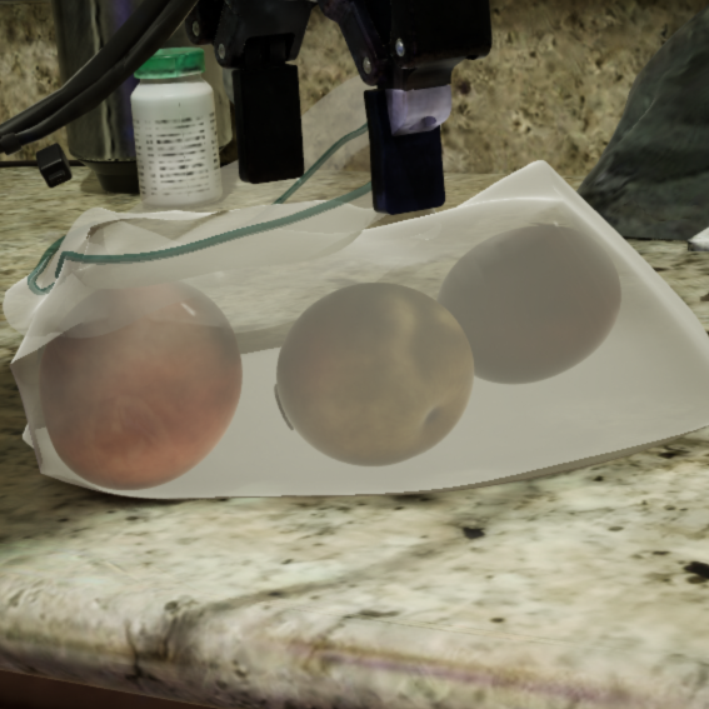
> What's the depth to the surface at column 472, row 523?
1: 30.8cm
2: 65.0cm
2: 65.0cm
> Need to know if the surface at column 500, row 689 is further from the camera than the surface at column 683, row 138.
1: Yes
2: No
2: No
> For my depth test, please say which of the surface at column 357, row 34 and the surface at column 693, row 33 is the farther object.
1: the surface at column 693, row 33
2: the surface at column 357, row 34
1: the surface at column 693, row 33
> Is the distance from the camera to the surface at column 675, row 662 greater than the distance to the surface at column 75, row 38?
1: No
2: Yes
1: No
